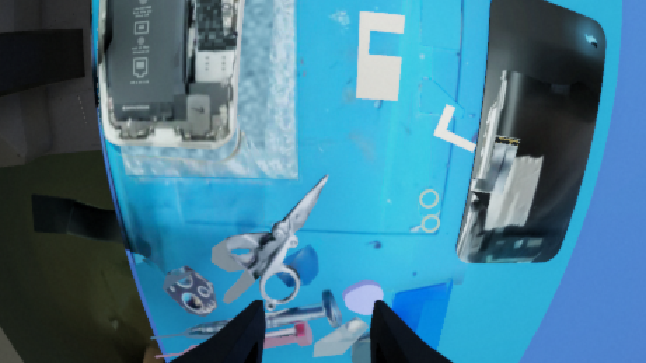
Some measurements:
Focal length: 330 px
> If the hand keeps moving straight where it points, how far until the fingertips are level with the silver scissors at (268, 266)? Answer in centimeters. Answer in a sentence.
To be level with the silver scissors at (268, 266), the gripper must still advance 5.9cm.
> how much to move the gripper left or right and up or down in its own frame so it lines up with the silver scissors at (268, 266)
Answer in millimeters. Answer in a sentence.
To center the silver scissors at (268, 266) on the tool axis, the gripper moves 29mm to the left and 21mm down.
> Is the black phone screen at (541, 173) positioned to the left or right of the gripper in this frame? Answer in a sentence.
From the hand's current position, the black phone screen at (541, 173) is to the right.
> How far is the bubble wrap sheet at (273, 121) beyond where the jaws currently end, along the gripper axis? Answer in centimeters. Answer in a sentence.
For the fingertips to be even with the bubble wrap sheet at (273, 121), the arm must advance 6.2cm.
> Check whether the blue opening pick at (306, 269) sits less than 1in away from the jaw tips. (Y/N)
N
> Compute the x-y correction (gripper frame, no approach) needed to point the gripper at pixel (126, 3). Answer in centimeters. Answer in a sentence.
The alignment correction needed for pixel (126, 3) in the gripper's own frame is 8.7cm to the left and 11.7cm up.
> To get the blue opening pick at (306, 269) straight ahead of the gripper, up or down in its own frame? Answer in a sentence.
In gripper coordinates, the vertical direction toward the blue opening pick at (306, 269) is down.
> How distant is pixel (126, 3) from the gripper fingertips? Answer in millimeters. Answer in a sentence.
Measured from the fingertips, pixel (126, 3) is 155mm away.
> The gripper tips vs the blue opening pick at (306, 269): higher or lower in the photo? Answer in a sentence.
In the photo, the gripper tips appear lower than the blue opening pick at (306, 269).
